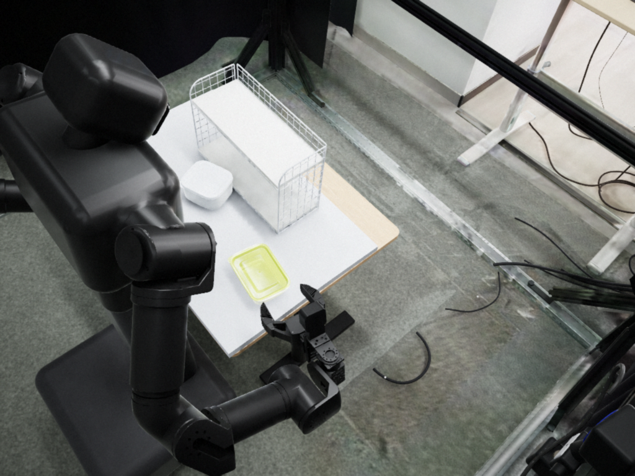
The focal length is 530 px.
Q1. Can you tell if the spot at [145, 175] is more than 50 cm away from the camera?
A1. yes

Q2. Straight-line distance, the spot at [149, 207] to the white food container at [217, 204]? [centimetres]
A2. 65.8 cm

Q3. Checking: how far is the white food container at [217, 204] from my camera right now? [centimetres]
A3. 148.3 cm

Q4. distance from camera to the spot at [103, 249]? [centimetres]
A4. 83.7 cm

